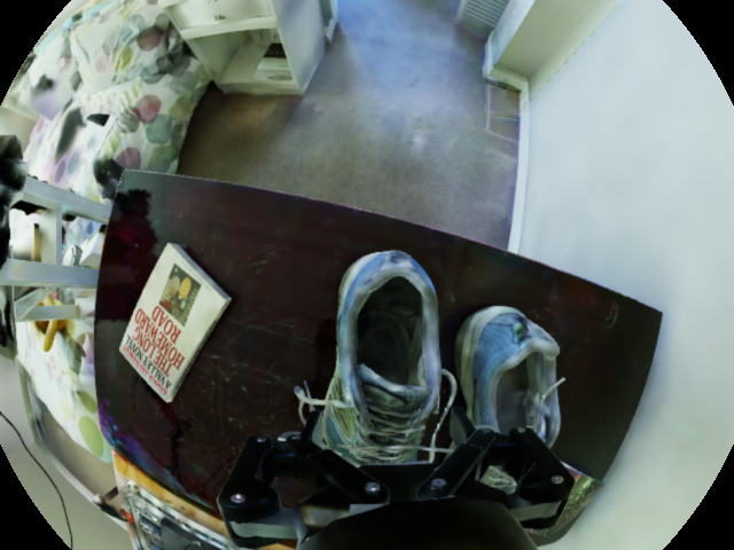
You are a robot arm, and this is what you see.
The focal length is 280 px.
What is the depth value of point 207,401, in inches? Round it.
About 11 in from the camera.
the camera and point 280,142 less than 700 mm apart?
no
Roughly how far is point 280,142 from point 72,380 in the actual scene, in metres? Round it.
Close to 1.44 m.
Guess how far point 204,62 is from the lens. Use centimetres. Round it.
Around 82 cm.
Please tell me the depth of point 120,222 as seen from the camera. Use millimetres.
I'd estimate 289 mm.
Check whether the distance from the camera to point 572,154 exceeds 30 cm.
yes
